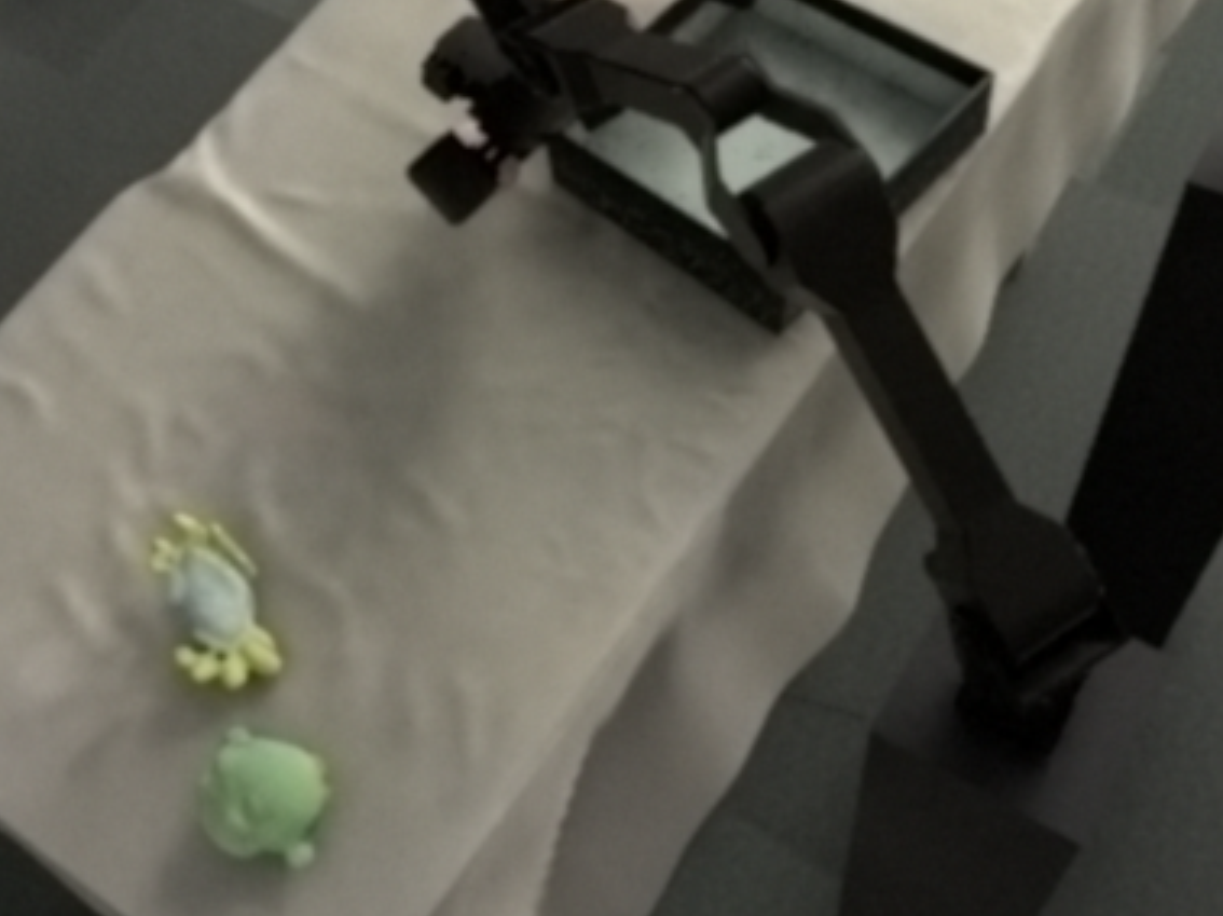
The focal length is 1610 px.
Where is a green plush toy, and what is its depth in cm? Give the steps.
Location: (286, 814)
Opposite edges: (200, 781), (322, 815)
Size in the image = √((322 - 200)² + (815 - 781)²) = 127 px
Real size ≈ 8.6 cm
Distance from the camera = focal length × real size / size in the image = 1610 × 8.6 / 127 = 109.0 cm
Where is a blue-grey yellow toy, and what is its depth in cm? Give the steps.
Location: (221, 626)
Opposite edges: (186, 514), (236, 688)
Size in the image = √((236 - 186)² + (688 - 514)²) = 181 px
Real size ≈ 13.5 cm
Distance from the camera = focal length × real size / size in the image = 1610 × 13.5 / 181 = 120.1 cm
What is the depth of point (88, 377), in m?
1.36
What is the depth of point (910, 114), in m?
1.34
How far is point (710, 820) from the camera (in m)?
1.81
